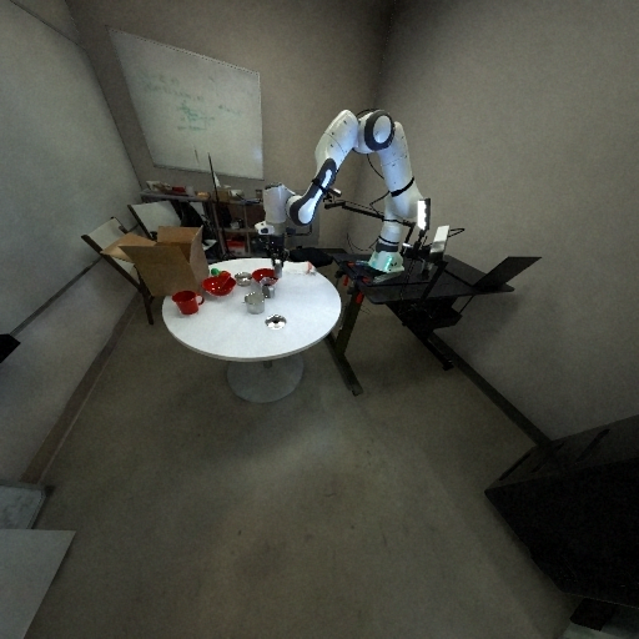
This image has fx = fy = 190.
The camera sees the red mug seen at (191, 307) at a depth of 0.82m.
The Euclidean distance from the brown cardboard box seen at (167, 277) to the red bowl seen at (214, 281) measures 0.20m.
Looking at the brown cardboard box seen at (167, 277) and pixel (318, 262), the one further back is pixel (318, 262).
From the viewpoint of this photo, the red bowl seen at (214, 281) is 1.01m away.
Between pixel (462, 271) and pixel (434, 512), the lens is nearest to pixel (434, 512).
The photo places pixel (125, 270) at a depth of 1.39m.
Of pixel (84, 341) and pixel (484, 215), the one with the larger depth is pixel (484, 215).
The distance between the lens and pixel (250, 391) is 1.34m.
